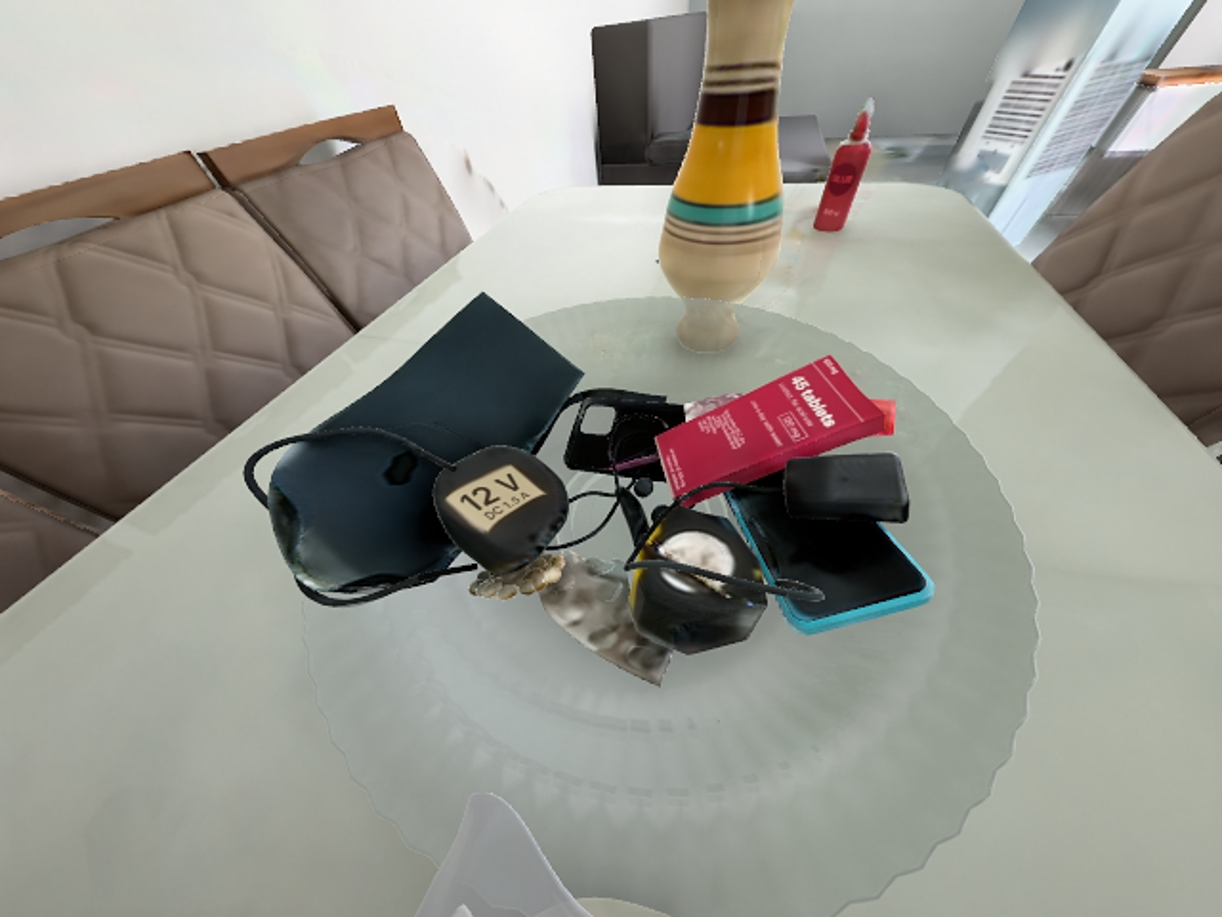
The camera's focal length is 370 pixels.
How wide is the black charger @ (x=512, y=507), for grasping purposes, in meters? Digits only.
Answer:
0.086
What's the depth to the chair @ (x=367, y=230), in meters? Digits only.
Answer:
0.733
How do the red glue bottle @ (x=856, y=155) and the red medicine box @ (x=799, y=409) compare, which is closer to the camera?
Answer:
red medicine box
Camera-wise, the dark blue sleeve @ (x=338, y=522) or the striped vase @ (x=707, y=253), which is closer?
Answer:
dark blue sleeve
